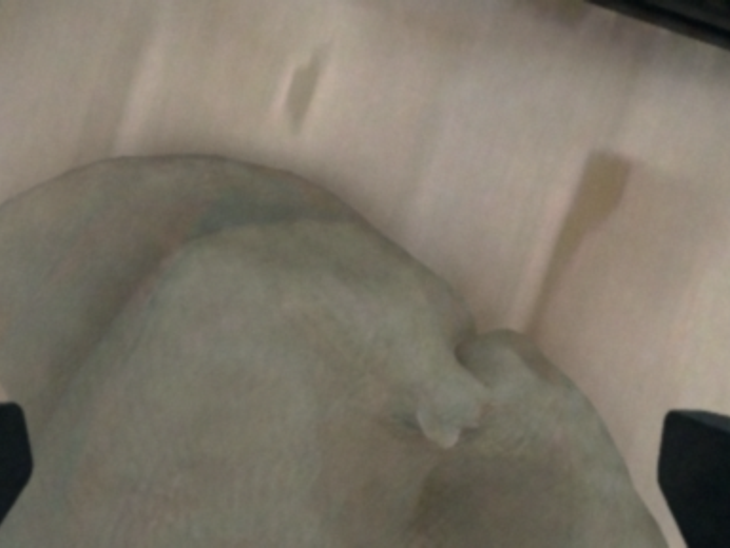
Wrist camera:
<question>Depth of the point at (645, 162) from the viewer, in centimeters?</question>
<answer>around 19.4 cm</answer>
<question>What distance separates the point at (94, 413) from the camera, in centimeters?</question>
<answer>around 12.3 cm</answer>
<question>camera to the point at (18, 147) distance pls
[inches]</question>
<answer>around 7.9 in</answer>
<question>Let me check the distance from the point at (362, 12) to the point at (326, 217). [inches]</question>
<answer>around 3.4 in</answer>
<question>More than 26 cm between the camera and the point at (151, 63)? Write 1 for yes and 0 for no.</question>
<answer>0</answer>
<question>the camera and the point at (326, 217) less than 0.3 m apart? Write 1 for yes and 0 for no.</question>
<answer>1</answer>
